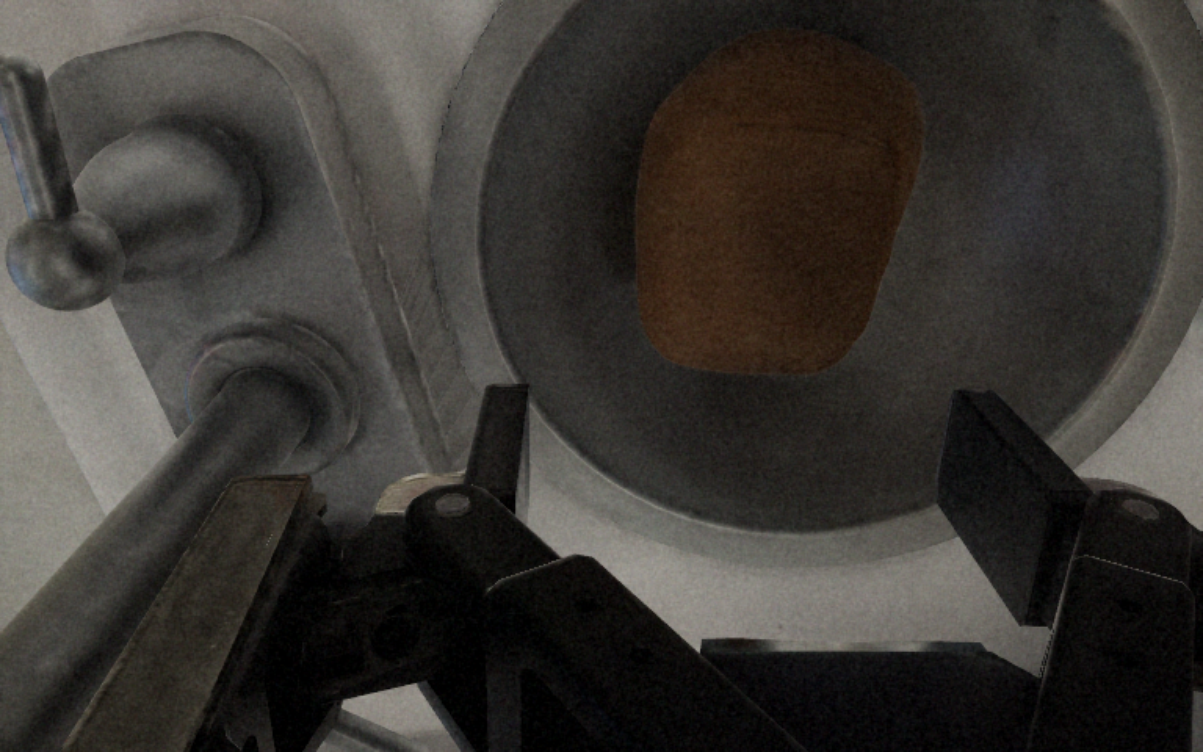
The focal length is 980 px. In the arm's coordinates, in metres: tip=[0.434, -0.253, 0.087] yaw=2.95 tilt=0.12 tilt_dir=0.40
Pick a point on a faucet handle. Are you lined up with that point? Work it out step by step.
Faucet handle: pixel (182, 163)
Where the gripper would land: (720, 322)
Offset right in the image ≈ -0.102 m
Offset up in the image ≈ 0.036 m
Image right, in the arm's axes = (cos(yaw), sin(yaw)) = (cos(2.95), sin(2.95)) = (-0.982, 0.190)
Image up, in the arm's axes = (-sin(yaw), cos(yaw)) = (-0.190, -0.982)
Move = offset right · image right + offset up · image up = -0.102 · (-0.982, 0.190) + 0.036 · (-0.190, -0.982) = (0.093, -0.055) m
Target = tip + move = (0.434, -0.253) + (0.093, -0.055) = (0.527, -0.308) m
Length of the move = √(0.093² + (-0.055)²) = 0.108 m
Lined up (within 0.02 m)? 0.108 ≥ 0.02, so no
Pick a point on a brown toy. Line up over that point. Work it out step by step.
Brown toy: pixel (821, 168)
Where the gripper would land: (720, 322)
Offset right in the image ≈ 0.016 m
Offset up in the image ≈ 0.036 m
Image right, in the arm's axes = (cos(yaw), sin(yaw)) = (cos(2.95), sin(2.95)) = (-0.982, 0.190)
Image up, in the arm's axes = (-sin(yaw), cos(yaw)) = (-0.190, -0.982)
Move = offset right · image right + offset up · image up = 0.016 · (-0.982, 0.190) + 0.036 · (-0.190, -0.982) = (-0.023, -0.032) m
Target = tip + move = (0.434, -0.253) + (-0.023, -0.032) = (0.411, -0.285) m
Length of the move = √((-0.023)² + (-0.032)²) = 0.039 m
Lined up to begin with (within 0.02 m)? 0.039 ≥ 0.02, so no
